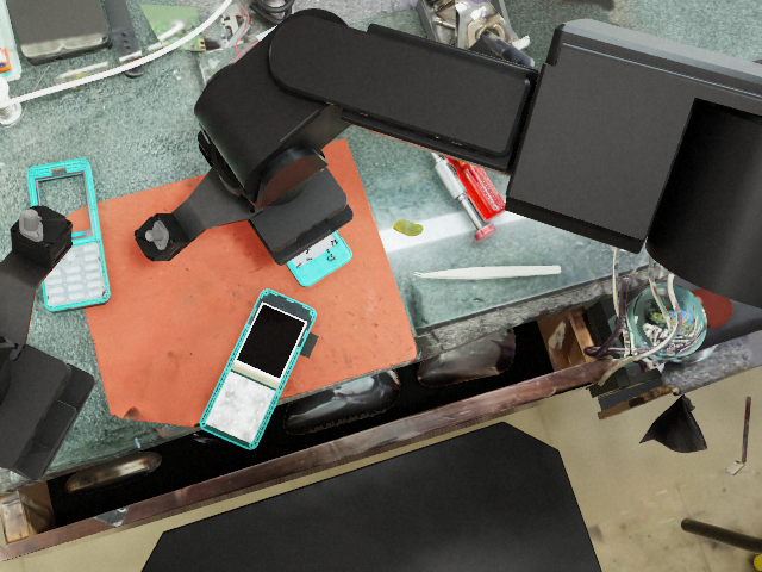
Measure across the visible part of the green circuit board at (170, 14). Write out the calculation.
Physical size ≈ 3.7 cm
Edge pixels: (151, 26), (186, 6)
Size in the image = √((186 − 151)² + (26 − 6)²) = 40 px
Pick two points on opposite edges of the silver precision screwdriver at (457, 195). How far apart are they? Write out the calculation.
Physical size ≈ 7.9 cm
Edge pixels: (434, 163), (488, 237)
Size in the image = √((488 − 434)² + (237 − 163)²) = 92 px
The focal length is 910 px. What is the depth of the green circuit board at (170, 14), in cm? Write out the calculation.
Distance from the camera = focal length × physical size ÷ size in the image = 910 × 3.7 ÷ 40 = 84.2 cm
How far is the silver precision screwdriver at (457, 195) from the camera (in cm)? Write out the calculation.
Distance from the camera = focal length × physical size ÷ size in the image = 910 × 7.9 ÷ 92 = 78.1 cm
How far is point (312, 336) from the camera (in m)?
0.75
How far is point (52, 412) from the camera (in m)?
0.53
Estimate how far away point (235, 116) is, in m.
0.54
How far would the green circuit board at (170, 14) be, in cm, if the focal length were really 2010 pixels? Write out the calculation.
Distance from the camera = focal length × physical size ÷ size in the image = 2010 × 3.7 ÷ 40 = 185.9 cm
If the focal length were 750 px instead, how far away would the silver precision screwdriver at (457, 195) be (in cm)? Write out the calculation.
Distance from the camera = focal length × physical size ÷ size in the image = 750 × 7.9 ÷ 92 = 64.4 cm
